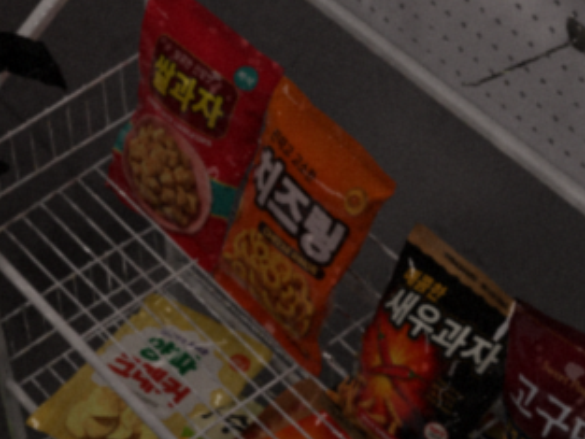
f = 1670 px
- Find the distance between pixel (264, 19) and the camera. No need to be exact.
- approx. 10 feet
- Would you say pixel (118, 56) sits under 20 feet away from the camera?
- yes
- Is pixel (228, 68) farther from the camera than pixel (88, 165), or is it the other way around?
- pixel (88, 165)
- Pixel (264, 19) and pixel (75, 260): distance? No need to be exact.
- approx. 2 feet
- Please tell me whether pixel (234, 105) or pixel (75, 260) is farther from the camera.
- pixel (75, 260)
